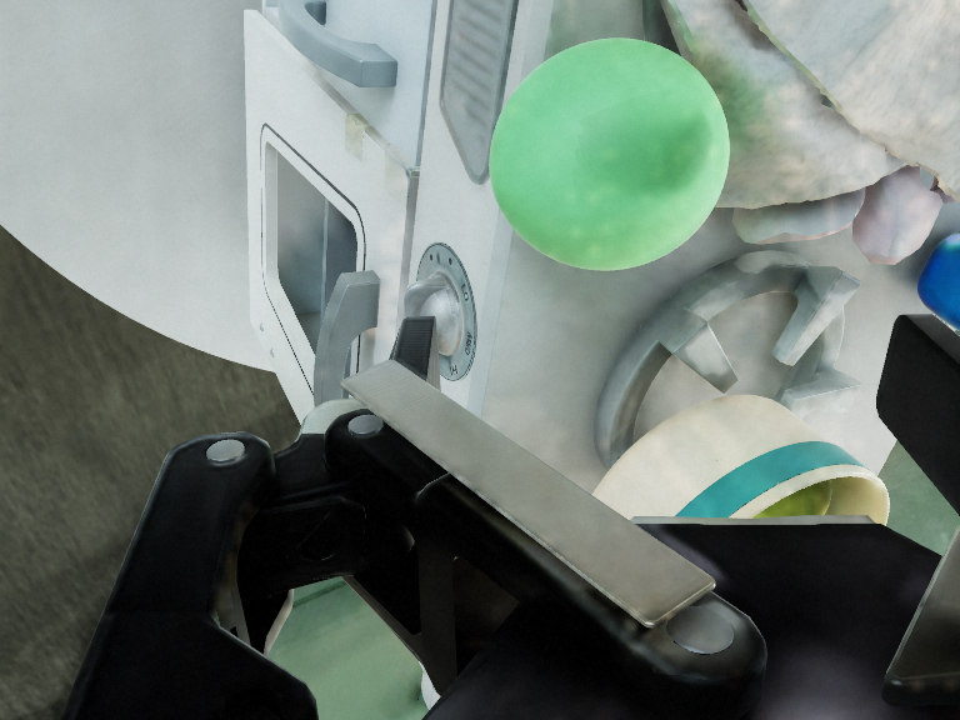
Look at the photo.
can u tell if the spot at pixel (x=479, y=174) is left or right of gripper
left

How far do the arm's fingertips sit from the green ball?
0.066 meters

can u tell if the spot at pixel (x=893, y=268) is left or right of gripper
right

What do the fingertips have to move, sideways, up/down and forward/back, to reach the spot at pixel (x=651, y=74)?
right by 0.009 meters, then up by 0.040 meters, then forward by 0.071 meters

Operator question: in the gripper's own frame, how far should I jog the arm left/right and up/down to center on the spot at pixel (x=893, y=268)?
right by 0.161 meters, then down by 0.072 meters

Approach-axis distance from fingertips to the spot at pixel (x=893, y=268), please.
0.225 meters

